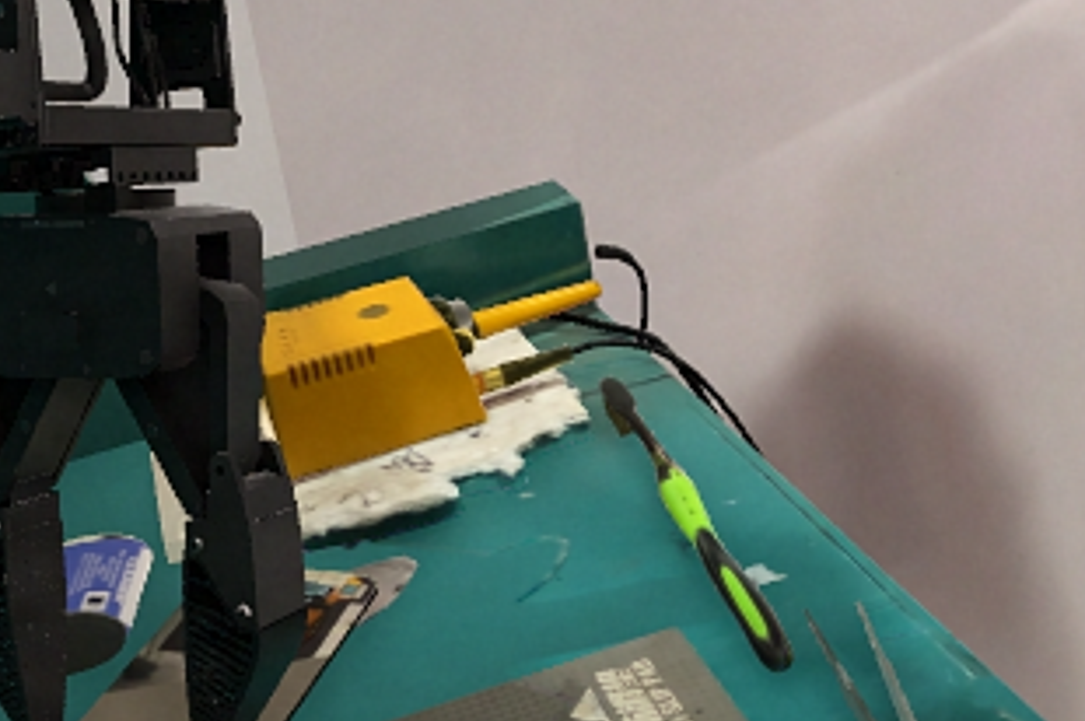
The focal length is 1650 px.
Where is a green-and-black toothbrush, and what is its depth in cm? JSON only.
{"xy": [701, 533], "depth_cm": 56.3}
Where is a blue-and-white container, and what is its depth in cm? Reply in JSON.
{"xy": [106, 575], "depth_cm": 57.9}
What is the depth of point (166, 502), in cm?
64.5
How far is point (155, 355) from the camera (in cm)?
46.9
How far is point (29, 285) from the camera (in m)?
0.49
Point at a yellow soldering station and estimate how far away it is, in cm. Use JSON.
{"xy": [376, 372], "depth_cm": 64.1}
